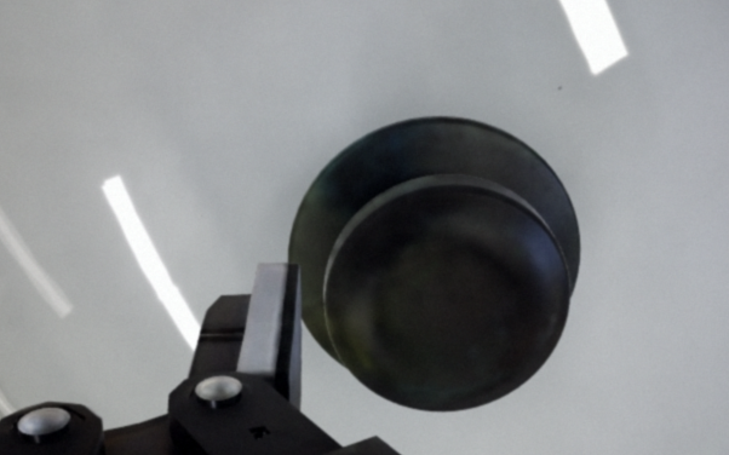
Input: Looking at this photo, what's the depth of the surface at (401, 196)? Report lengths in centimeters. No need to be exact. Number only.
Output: 18
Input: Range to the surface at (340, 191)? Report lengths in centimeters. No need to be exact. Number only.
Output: 19
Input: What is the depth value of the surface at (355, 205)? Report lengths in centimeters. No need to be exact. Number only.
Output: 19
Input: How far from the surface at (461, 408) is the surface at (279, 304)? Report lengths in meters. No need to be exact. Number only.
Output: 0.07
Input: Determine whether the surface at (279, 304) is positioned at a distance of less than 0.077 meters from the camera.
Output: no
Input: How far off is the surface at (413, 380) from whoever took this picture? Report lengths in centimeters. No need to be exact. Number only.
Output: 18
